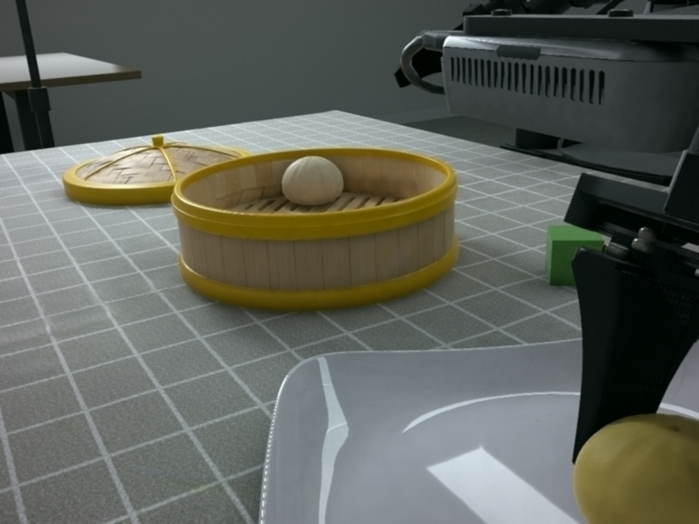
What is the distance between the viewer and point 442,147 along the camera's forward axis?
3.134 ft

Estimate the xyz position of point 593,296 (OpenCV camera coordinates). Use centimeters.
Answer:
(7.8, 1.1, 23.0)

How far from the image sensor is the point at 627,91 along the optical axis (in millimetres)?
154

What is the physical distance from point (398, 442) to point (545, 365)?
9.3cm

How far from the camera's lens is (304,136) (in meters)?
1.07

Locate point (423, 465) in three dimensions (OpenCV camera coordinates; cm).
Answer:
(3.1, 8.6, 30.5)

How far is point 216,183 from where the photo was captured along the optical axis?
612 millimetres

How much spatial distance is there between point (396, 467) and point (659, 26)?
0.21m

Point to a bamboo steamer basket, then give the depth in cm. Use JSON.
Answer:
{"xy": [230, 262], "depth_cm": 48.3}

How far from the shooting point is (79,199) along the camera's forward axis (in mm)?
769

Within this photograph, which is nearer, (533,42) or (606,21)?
(606,21)

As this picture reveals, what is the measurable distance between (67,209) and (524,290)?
0.49m

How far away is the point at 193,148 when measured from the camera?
2.751 feet

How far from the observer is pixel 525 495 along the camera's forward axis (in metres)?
0.28

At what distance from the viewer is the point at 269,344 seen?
43.4 cm

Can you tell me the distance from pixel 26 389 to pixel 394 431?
21.0cm

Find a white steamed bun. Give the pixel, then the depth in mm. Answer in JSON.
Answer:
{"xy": [314, 183], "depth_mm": 607}

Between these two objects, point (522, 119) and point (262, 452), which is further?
point (262, 452)
